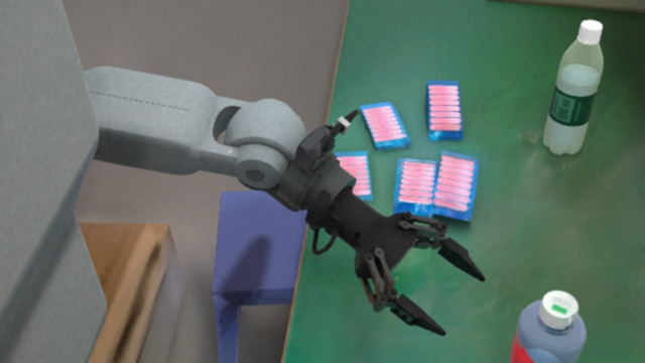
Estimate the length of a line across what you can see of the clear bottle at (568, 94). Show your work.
Physical size ≈ 6.3 cm
Edges: (553, 90), (594, 101)
Size in pixels = √((594 - 553)² + (101 - 90)²) = 42 px
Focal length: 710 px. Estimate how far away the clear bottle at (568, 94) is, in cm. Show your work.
Distance = focal length × physical size / size in pixels = 710 × 6.3 / 42 = 106.5 cm
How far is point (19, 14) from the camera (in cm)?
41.2
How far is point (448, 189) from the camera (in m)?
1.043
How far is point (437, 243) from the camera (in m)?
0.798
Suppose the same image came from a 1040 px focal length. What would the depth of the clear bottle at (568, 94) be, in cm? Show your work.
Distance = focal length × physical size / size in pixels = 1040 × 6.3 / 42 = 156.0 cm
